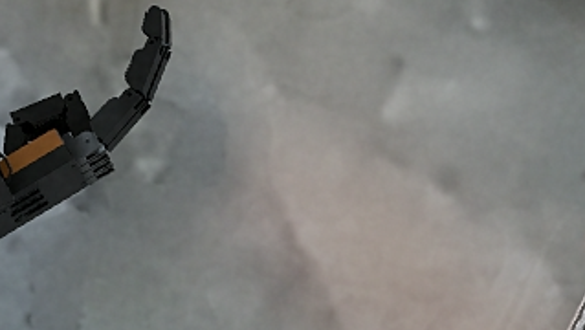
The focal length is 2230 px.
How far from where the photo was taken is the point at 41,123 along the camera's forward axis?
208.7cm

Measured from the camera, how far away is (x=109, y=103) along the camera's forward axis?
79.72 inches

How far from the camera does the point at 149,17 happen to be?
2.038m

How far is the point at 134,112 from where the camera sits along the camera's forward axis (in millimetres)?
2045

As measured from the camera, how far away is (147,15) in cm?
203.8
